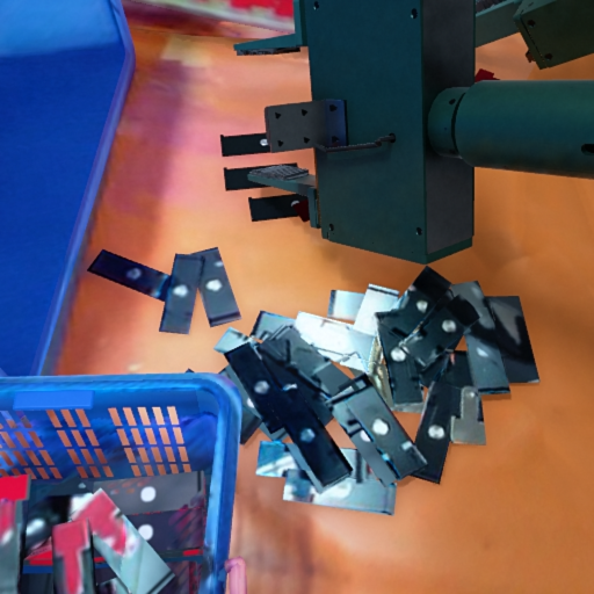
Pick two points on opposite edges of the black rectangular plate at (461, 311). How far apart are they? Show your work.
True span ≈ 2.1 cm
Edges: (430, 318), (452, 342)
Apparent span = sqrt((452 - 430)^2 + (342 - 318)^2) = 33 px
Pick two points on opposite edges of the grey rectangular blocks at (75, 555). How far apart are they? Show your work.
True span ≈ 2.1 cm
Edges: (52, 557), (93, 555)
Apparent span = sqrt((93 - 52)^2 + (557 - 555)^2) = 41 px
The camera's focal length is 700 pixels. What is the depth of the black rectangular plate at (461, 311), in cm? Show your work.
Depth = focal length * true span / apparent span = 700 * 2.1 / 33 = 44.5 cm
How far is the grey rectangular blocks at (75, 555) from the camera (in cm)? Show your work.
Depth = focal length * true span / apparent span = 700 * 2.1 / 41 = 35.9 cm
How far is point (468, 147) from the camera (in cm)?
34.8
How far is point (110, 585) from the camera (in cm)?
35.9
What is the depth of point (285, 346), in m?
0.456
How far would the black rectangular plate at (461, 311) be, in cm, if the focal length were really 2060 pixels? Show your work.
Depth = focal length * true span / apparent span = 2060 * 2.1 / 33 = 131.1 cm
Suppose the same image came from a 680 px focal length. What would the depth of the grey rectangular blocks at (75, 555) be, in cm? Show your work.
Depth = focal length * true span / apparent span = 680 * 2.1 / 41 = 34.8 cm
